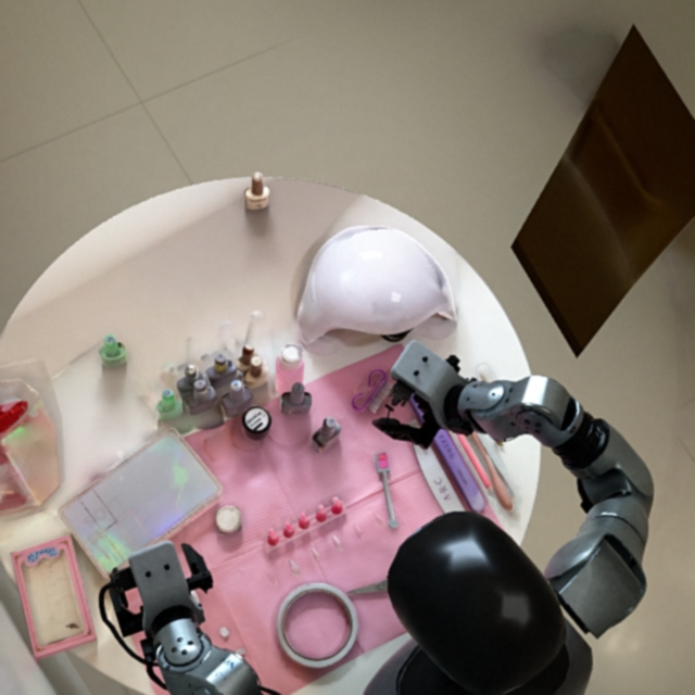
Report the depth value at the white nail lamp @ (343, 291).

136 centimetres.

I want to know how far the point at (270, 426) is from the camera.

135 centimetres.

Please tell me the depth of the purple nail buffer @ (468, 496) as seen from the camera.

135 centimetres.

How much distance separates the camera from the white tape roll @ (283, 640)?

126 centimetres.

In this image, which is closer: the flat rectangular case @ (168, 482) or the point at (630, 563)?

The point at (630, 563).

